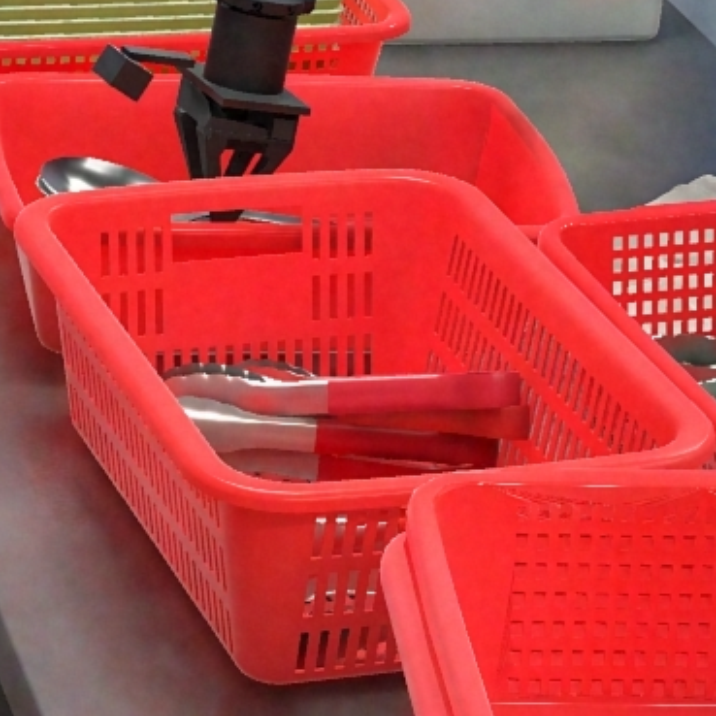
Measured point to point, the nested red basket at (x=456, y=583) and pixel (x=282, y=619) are 0.19 m apart.
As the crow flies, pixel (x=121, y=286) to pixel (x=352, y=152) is 0.40 m.
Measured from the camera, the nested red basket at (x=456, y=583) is 2.12 m away.
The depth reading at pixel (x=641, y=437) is 2.39 m.
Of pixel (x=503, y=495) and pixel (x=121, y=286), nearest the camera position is pixel (x=503, y=495).
